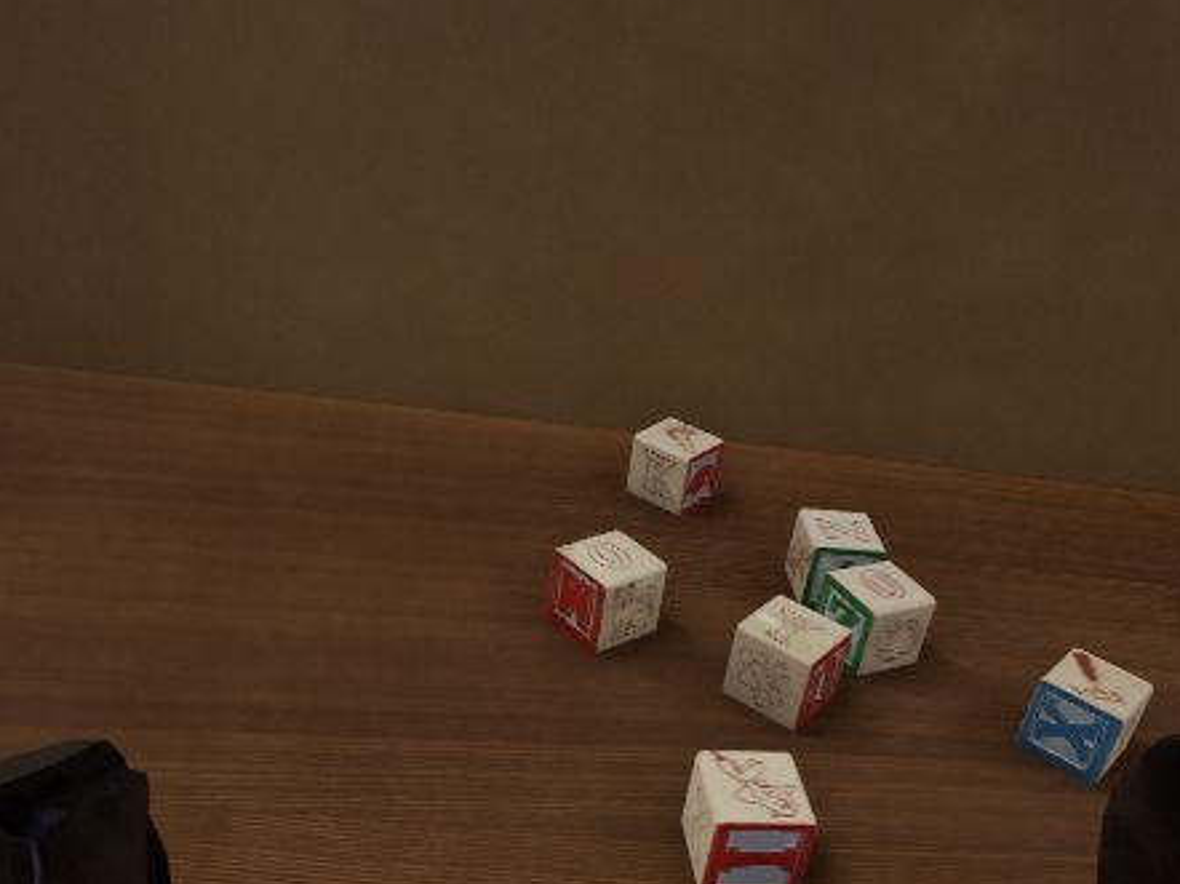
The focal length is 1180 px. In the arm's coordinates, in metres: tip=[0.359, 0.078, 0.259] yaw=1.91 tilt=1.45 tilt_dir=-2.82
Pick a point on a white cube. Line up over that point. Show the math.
White cube: at (618, 604)
Where the gripper would land: below the image
Offset right in the image: about 0.023 m
Offset up in the image: about 0.292 m
Image right, in the arm's axes = (cos(yaw), sin(yaw)) = (cos(1.91), sin(1.91)) = (-0.333, 0.943)
Image up, in the arm's axes = (-sin(yaw), cos(yaw)) = (-0.943, -0.333)
Move = offset right * image right + offset up * image up = 0.023 * (-0.333, 0.943) + 0.292 * (-0.943, -0.333) = (-0.283, -0.076) m
Goal = tip + move = (0.359, 0.078) + (-0.283, -0.076) = (0.076, 0.002) m
Length of the move = sqrt((-0.283)^2 + (-0.076)^2) = 0.293 m
Lined up to begin with (within 0.02 m)? 0.293 >= 0.02, so no
